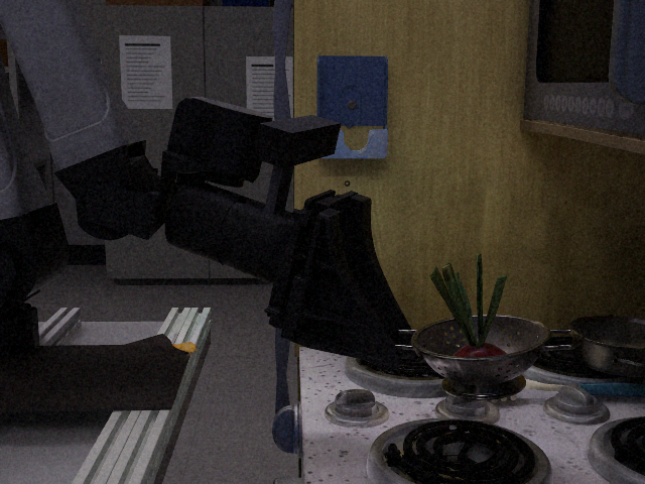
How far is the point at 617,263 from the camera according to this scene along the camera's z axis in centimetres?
83.7

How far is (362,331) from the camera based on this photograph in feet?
1.839

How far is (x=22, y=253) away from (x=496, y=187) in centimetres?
46.8

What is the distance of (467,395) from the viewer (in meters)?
0.541

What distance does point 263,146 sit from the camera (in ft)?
1.762

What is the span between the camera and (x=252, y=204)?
595 millimetres

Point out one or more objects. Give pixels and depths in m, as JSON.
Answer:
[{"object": "silver colander", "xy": [477, 384], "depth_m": 0.534}, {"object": "pasta spoon", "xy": [637, 391], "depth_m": 0.693}, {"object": "onion", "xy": [454, 293], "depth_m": 0.548}, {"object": "stove knob", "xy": [365, 404], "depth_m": 0.656}, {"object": "dark blue disc", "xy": [280, 435], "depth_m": 0.772}]

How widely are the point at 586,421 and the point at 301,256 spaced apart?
0.933 ft

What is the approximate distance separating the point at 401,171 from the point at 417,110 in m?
0.065

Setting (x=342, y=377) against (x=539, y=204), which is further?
(x=539, y=204)

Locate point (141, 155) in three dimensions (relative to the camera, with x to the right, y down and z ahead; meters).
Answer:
(-0.148, -0.070, 0.636)

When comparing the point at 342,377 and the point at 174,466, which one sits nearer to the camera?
the point at 342,377

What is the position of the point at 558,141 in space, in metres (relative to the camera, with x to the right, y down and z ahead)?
(0.245, -0.104, 0.807)

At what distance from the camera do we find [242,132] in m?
0.579

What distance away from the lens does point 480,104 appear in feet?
2.607

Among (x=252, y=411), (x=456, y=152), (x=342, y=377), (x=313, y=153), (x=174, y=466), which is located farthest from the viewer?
(x=252, y=411)

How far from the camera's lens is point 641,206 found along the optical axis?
82.5 cm

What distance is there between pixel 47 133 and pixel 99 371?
18.5 cm
